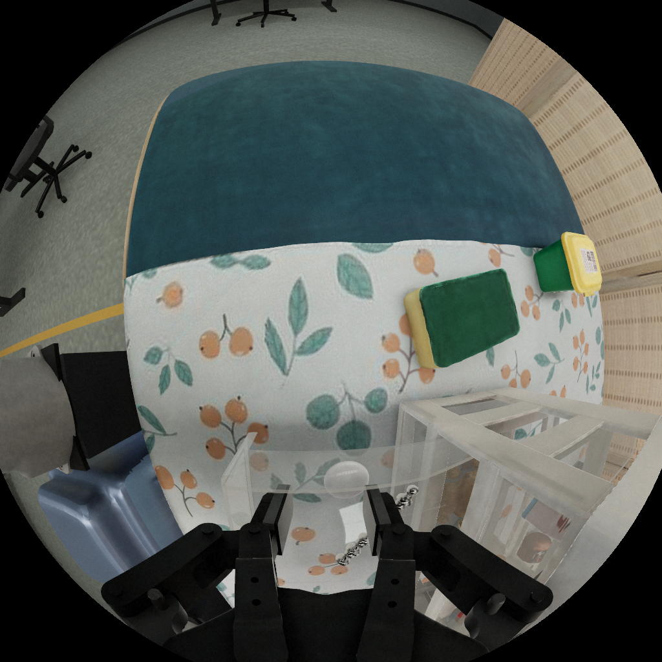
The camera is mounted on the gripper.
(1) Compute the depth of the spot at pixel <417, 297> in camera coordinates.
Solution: 19.5cm
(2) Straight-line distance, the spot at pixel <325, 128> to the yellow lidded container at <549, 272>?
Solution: 32.1cm
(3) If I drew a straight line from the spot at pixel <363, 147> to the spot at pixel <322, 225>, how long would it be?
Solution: 11.9cm
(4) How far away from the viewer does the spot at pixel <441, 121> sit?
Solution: 23.9cm
